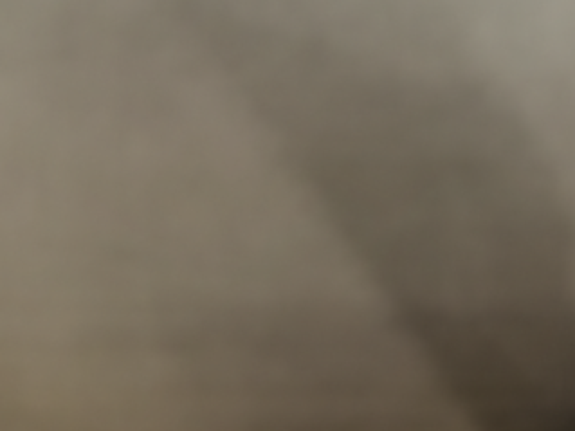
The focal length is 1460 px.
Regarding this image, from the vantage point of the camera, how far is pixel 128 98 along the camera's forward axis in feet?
0.478

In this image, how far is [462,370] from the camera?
154mm

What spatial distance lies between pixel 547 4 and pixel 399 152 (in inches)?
0.81

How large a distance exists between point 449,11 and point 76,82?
0.038 m

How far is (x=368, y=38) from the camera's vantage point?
0.147 meters

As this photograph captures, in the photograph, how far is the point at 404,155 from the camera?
150mm

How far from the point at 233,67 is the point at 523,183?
32mm

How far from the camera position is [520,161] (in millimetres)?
151

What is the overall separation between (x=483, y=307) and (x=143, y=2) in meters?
0.047

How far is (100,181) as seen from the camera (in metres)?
0.147

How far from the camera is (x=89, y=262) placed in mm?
149

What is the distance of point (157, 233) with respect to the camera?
14.9 centimetres

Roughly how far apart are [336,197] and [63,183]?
0.028 metres

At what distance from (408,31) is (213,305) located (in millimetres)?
34

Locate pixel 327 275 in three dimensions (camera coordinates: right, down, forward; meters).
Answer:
(0.004, 0.006, 0.152)

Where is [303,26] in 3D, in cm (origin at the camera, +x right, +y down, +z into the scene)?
(0.2, -1.9, 14.6)

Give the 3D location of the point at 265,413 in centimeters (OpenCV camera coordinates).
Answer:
(-0.2, 2.0, 15.2)

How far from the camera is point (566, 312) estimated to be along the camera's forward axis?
15.5 cm
